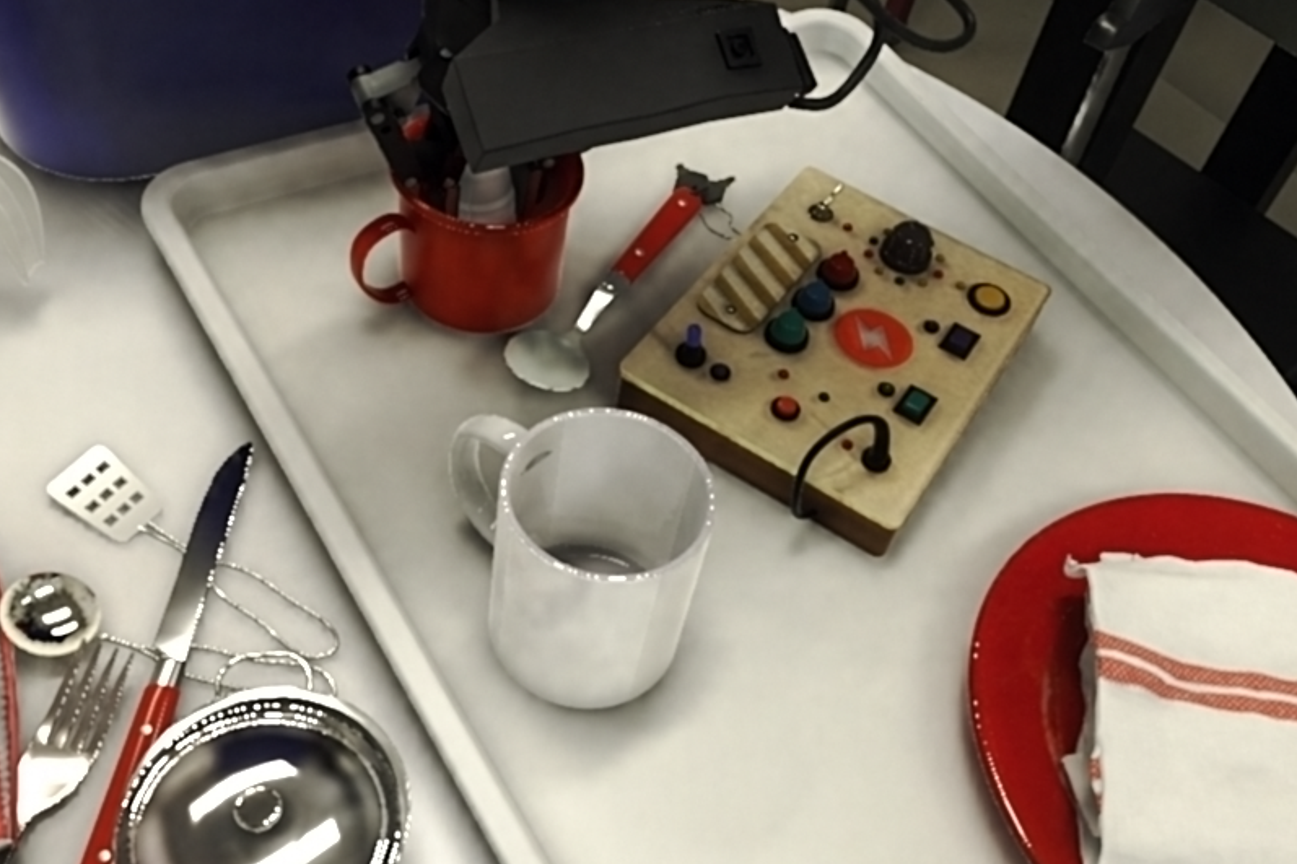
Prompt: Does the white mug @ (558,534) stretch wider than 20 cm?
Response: no

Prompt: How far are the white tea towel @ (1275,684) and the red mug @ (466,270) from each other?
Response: About 39.2 cm, straight-line.

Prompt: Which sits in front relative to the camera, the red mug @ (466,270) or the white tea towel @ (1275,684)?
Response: I'd say the white tea towel.

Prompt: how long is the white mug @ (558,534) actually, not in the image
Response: Approximately 12.1 cm.

